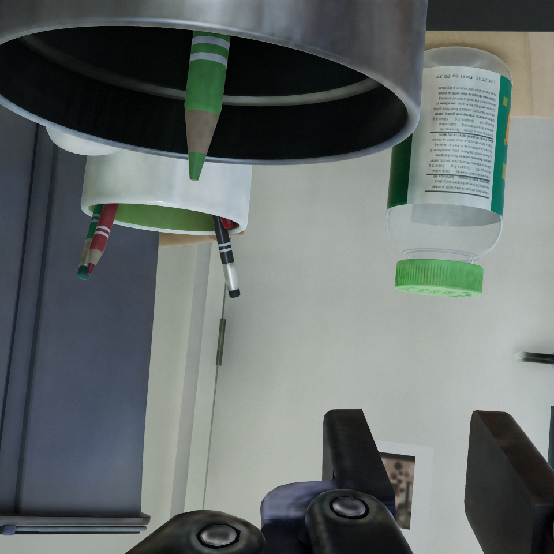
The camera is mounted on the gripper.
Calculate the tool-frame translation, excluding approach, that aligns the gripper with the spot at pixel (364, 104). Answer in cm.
0.8 centimetres to the left; 6.3 centimetres up
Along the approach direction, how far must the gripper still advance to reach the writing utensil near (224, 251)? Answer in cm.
31.0 centimetres
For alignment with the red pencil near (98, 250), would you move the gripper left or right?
Left
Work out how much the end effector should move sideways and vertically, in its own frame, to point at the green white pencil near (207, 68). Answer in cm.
3.9 centimetres to the left; 7.0 centimetres up
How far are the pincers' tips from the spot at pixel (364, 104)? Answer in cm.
7.0 centimetres
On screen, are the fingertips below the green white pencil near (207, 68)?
Yes
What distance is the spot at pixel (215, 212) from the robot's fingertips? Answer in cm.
26.9 centimetres
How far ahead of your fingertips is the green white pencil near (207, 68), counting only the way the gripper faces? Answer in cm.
0.9 centimetres
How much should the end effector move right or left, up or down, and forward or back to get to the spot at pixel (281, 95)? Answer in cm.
2.5 centimetres to the left; 6.4 centimetres up; 4.3 centimetres forward
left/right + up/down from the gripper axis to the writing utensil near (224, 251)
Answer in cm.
4.6 centimetres to the left; 2.7 centimetres down
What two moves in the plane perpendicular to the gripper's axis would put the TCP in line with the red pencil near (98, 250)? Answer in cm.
10.3 centimetres to the left; 1.4 centimetres down
